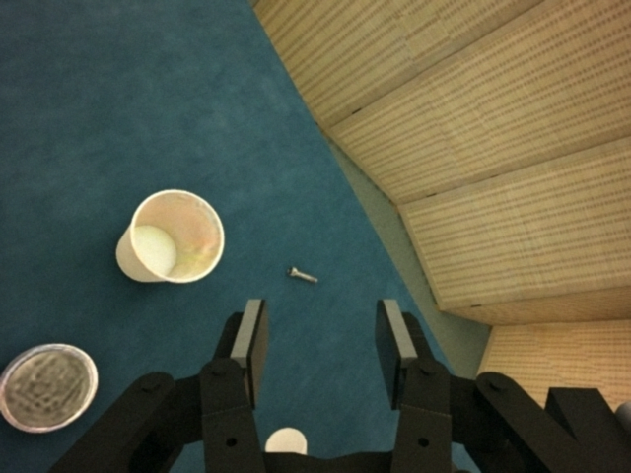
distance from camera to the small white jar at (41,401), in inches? roughly 11.2 inches
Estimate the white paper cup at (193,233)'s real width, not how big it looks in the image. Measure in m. roughly 0.081 meters
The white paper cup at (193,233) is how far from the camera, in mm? roughly 369 millimeters
